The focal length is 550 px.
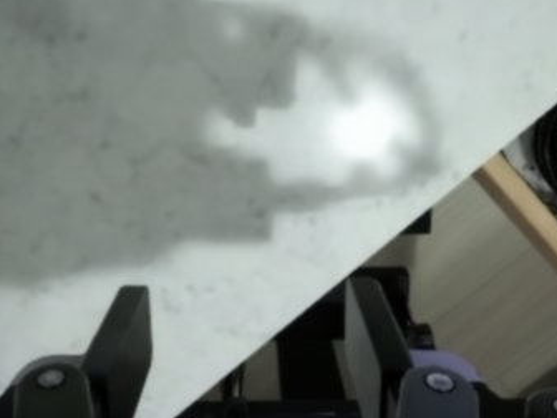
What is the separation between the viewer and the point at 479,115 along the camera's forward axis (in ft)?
0.875

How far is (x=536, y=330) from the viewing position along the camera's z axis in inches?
56.20

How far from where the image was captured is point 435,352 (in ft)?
0.377

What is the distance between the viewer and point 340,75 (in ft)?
0.845

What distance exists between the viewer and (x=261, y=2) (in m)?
0.244

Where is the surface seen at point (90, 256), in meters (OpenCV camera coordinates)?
(-0.099, 0.024, 0.286)

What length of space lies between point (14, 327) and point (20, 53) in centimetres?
14.9

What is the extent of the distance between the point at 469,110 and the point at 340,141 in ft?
0.209

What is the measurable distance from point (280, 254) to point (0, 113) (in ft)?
0.516

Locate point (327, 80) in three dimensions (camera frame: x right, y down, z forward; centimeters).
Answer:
(2.3, -6.2, 25.8)

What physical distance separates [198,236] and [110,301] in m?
0.061

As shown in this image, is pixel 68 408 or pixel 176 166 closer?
pixel 68 408

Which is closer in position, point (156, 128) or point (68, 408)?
point (68, 408)

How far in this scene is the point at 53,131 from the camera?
0.860ft

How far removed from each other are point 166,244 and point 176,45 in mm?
102

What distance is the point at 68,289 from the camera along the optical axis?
0.960 ft

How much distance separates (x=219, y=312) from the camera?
300mm

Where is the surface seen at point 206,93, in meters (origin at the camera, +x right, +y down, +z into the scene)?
(-0.035, -0.056, 0.258)

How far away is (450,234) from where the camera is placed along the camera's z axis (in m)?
1.329

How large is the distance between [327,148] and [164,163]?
0.081m
